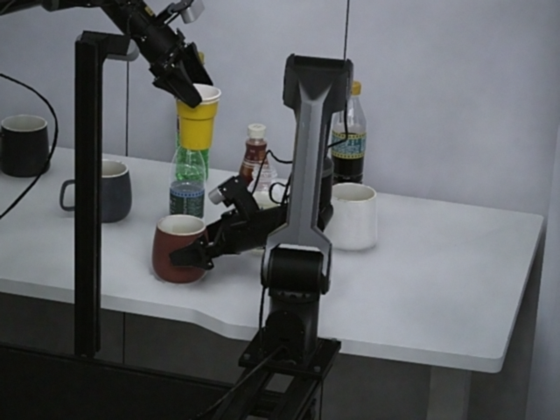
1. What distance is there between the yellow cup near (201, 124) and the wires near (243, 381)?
approx. 0.46 metres
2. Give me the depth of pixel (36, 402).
approx. 2.51 metres
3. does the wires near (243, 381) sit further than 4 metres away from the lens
no
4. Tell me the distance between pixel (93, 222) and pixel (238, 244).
approx. 0.32 metres
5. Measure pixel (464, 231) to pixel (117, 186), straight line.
approx. 0.60 metres
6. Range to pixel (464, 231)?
approx. 3.12 metres
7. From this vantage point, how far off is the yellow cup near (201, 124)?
approx. 2.78 metres
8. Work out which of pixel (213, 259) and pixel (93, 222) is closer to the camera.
pixel (93, 222)
